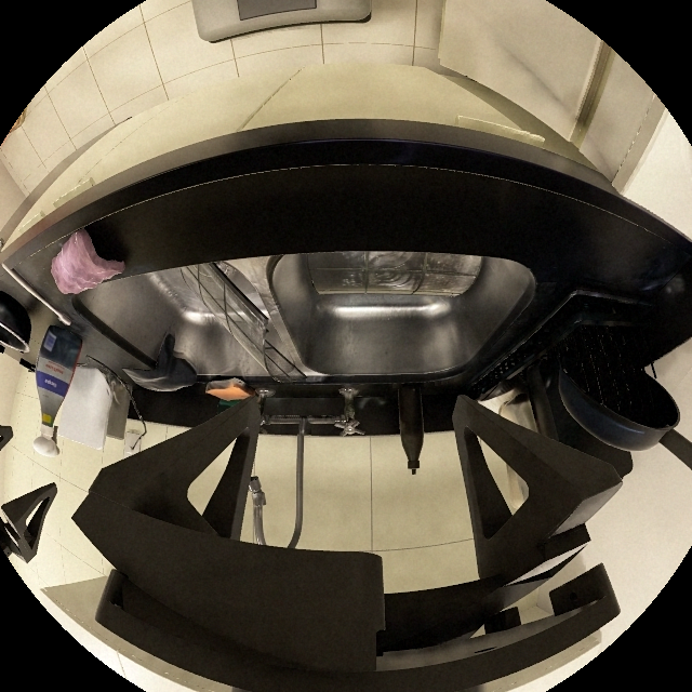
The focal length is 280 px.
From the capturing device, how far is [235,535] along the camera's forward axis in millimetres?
83

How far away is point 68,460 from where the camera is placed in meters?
0.606

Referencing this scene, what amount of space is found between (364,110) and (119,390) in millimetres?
865

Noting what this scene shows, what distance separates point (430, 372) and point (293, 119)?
0.548 m

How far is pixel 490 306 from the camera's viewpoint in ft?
1.395

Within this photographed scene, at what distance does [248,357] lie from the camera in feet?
2.077

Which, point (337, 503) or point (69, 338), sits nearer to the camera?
point (69, 338)

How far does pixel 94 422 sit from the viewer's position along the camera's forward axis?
1.532 feet

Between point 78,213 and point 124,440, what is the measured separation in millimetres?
813

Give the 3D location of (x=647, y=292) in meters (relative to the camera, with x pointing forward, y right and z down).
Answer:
(0.247, 0.491, -0.087)

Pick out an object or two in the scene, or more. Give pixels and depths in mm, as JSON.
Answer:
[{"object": "white flat panel", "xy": [84, 388], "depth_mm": 507}, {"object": "tap", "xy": [264, 393], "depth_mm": 631}, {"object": "curved mesh panel", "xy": [239, 317], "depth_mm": 354}, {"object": "dark cloth", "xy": [169, 376], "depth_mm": 572}, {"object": "spray bottle", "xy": [62, 350], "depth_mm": 334}, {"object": "black dish rack", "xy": [581, 322], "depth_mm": 259}]

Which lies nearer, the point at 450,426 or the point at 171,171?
the point at 171,171

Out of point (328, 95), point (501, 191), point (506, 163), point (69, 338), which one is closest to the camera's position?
point (506, 163)

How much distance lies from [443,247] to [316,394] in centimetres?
51.2

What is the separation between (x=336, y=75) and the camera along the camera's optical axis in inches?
14.60

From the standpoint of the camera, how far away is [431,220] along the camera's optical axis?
0.674ft

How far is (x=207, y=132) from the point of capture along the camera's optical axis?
0.759 ft

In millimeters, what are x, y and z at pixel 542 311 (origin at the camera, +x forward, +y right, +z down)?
(325, 283, -49)
